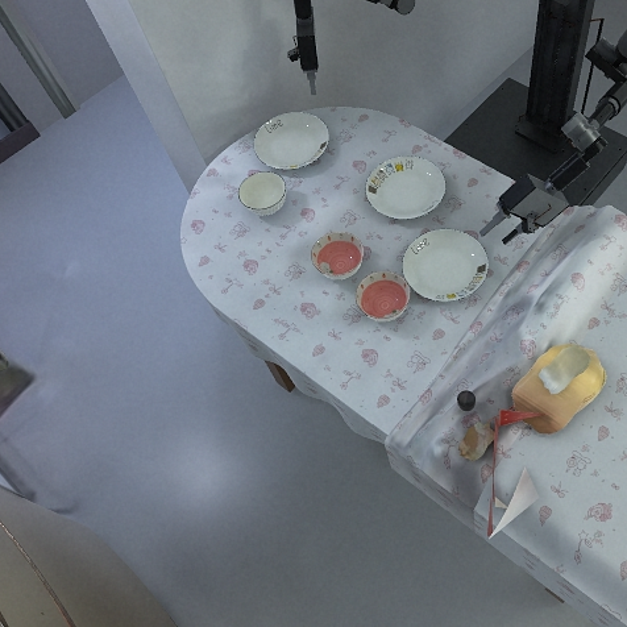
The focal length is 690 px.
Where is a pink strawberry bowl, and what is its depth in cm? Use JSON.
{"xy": [343, 256], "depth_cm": 167.0}
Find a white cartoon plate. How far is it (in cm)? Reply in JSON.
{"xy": [279, 149], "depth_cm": 185.5}
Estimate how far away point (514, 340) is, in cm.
144.8
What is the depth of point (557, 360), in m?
1.360
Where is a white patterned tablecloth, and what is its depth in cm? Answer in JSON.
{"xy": [536, 300], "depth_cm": 149.7}
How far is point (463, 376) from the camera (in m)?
1.480
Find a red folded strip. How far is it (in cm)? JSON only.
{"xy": [507, 416], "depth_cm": 134.1}
